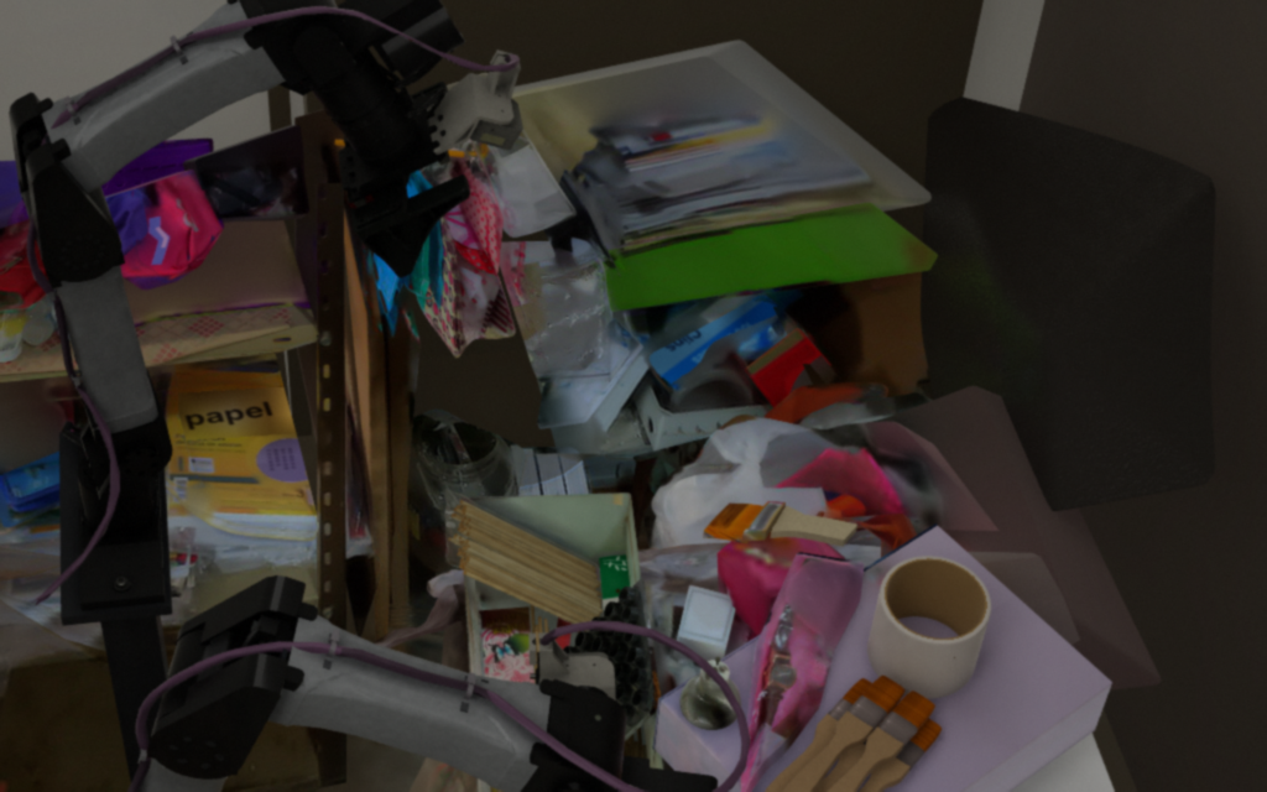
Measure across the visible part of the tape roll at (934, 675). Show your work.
Physical size ≈ 8.4 cm
Opposite edges: (874, 614), (983, 639)
Apparent size = sqrt((983 - 874)^2 + (639 - 614)^2) = 112 px
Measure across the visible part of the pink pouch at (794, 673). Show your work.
Physical size ≈ 6.0 cm
Opposite edges: (753, 658), (825, 685)
Apparent size = sqrt((825 - 753)^2 + (685 - 658)^2) = 77 px
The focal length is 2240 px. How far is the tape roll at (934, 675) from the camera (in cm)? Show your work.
Distance from the camera = focal length * physical size / apparent size = 2240 * 8.4 / 112 = 168.0 cm
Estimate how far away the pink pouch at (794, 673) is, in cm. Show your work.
Distance from the camera = focal length * physical size / apparent size = 2240 * 6.0 / 77 = 174.5 cm
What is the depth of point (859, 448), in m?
2.355
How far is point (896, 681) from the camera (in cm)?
173.9
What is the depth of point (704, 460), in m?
2.342
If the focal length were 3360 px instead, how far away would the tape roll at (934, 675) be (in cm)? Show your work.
Distance from the camera = focal length * physical size / apparent size = 3360 * 8.4 / 112 = 252.0 cm
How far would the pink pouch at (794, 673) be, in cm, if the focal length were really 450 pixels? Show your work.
Distance from the camera = focal length * physical size / apparent size = 450 * 6.0 / 77 = 35.1 cm
